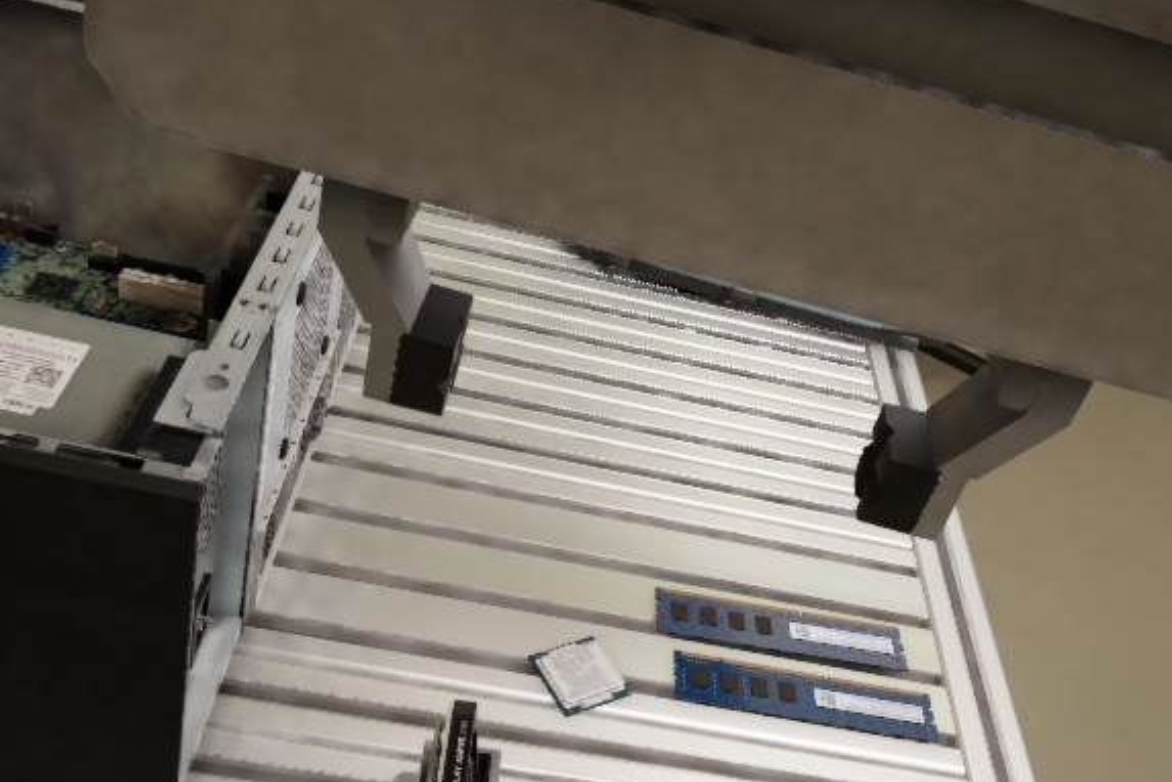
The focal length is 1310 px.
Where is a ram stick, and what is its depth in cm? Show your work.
Pixel: (847, 707)
Opposite edges: (675, 674), (934, 719)
Size in pixels = √((934 - 675)² + (719 - 674)²) = 263 px
Physical size ≈ 13.3 cm
Distance = focal length × physical size / size in pixels = 1310 × 13.3 / 263 = 66.2 cm
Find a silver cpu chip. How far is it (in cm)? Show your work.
Pixel: (579, 672)
Opposite edges: (546, 687), (613, 664)
Size in pixels = √((613 - 546)² + (687 - 664)²) = 71 px
Physical size ≈ 3.5 cm
Distance = focal length × physical size / size in pixels = 1310 × 3.5 / 71 = 64.6 cm
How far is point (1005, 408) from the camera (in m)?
0.227
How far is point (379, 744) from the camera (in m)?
0.560
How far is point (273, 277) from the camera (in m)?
0.507
